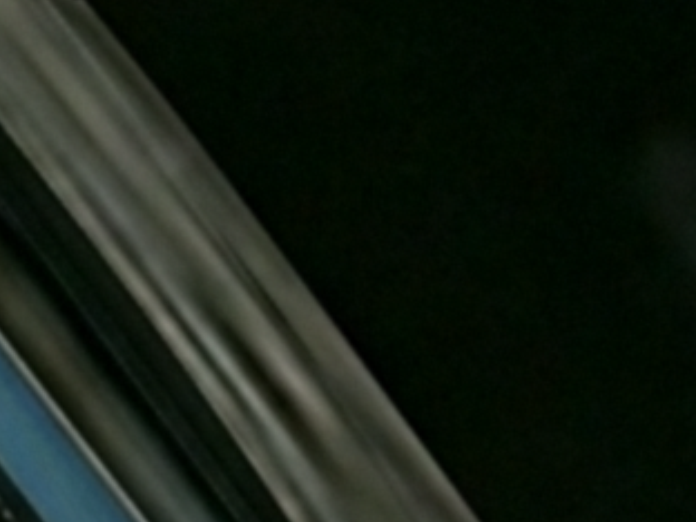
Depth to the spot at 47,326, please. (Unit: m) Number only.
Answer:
0.62
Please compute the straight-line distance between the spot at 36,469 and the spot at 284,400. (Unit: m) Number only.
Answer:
0.11
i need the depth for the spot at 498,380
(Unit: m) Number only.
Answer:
0.60
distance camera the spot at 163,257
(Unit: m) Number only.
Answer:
0.60
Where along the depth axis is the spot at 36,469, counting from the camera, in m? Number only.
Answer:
0.70
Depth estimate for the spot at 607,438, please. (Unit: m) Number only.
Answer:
0.60
